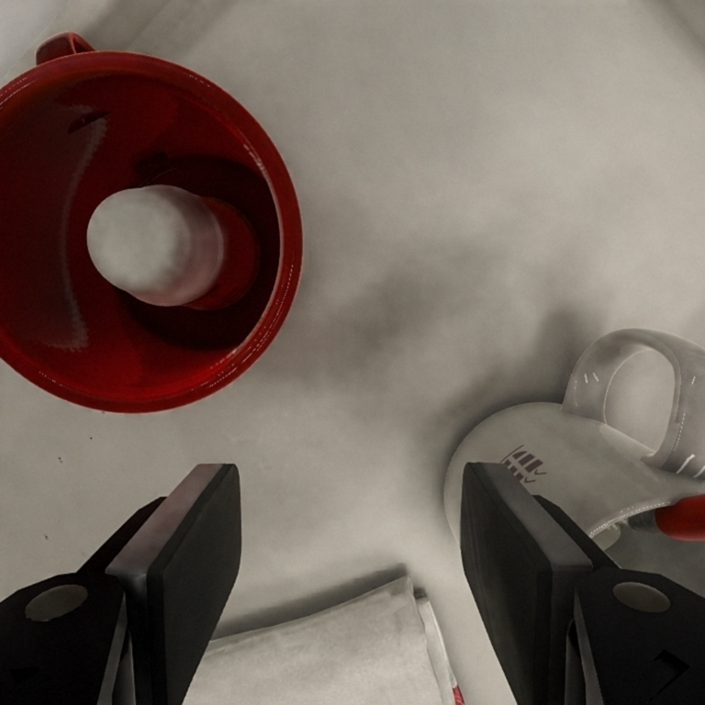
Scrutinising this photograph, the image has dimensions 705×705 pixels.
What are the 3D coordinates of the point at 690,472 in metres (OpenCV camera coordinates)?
(0.093, 0.033, 0.136)

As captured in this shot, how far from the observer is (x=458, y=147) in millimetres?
203

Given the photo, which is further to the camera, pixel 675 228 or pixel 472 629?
pixel 472 629

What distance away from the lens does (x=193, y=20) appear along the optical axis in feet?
0.64

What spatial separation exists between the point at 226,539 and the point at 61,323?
0.11m

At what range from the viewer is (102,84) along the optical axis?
12.6cm

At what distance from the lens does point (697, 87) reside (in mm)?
203

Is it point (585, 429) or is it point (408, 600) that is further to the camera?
point (408, 600)

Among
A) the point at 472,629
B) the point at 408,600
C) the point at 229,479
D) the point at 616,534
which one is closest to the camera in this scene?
the point at 229,479

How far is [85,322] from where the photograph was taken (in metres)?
0.17

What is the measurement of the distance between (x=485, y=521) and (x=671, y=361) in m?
0.10

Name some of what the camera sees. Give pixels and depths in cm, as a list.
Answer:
- small white container (212, 248): 15.1 cm

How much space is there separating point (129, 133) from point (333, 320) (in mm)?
100

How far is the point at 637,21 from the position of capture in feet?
0.65

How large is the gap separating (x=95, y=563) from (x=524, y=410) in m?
0.18

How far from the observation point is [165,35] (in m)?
0.19

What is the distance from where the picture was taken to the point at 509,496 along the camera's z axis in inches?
2.93

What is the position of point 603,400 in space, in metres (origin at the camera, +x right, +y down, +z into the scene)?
(0.101, 0.019, 0.201)
